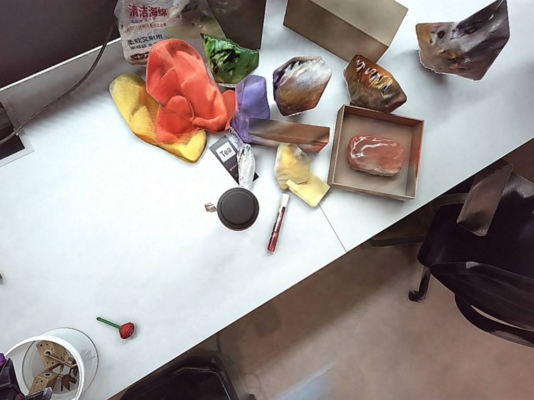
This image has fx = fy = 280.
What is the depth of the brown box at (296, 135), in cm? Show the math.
Actual span ≈ 17.5 cm
Opposite edges: (248, 130), (329, 140)
Span in the image = √((329 - 248)² + (140 - 130)²) = 82 px
Depth = focal length × actual span / span in the image = 280 × 17.5 / 82 = 59.8 cm
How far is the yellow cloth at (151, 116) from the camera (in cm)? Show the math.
Actual span ≈ 26.1 cm
Opposite edges: (111, 83), (199, 157)
Span in the image = √((199 - 111)² + (157 - 83)²) = 115 px
Depth = focal length × actual span / span in the image = 280 × 26.1 / 115 = 63.5 cm
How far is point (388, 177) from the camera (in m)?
0.696
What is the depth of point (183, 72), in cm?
59.0
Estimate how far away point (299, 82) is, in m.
0.583
